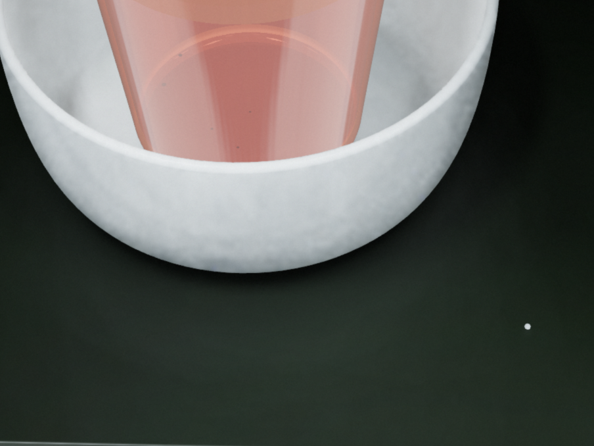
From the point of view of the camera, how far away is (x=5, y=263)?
1.561 feet

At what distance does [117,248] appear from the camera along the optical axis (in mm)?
478

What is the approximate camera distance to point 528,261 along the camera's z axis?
1.556 ft

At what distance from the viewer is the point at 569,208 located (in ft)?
1.591

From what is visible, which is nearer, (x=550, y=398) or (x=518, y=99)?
(x=550, y=398)

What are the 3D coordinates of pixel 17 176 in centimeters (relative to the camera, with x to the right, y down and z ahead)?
(-6.8, -1.1, 49.4)

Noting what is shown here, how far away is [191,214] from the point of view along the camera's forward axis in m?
0.440

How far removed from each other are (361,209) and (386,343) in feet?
0.107

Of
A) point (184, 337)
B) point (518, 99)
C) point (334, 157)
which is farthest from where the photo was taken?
point (518, 99)

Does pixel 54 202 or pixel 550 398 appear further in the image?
pixel 54 202

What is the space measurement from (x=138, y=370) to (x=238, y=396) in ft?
0.078

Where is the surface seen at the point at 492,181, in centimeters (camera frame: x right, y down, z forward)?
(4.7, -1.0, 49.1)

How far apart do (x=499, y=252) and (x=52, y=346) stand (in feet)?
0.350

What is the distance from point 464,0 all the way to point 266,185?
87mm

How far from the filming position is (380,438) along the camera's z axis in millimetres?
443

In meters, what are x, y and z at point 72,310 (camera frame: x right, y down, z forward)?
(-0.052, 0.020, 0.467)

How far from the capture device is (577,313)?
0.464 meters

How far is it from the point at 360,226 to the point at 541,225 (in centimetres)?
5.1

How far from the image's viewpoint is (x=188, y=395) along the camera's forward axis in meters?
0.451

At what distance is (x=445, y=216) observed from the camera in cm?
48.4

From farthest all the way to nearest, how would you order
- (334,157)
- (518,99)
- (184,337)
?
(518,99) → (184,337) → (334,157)

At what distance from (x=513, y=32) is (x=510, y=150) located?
41mm
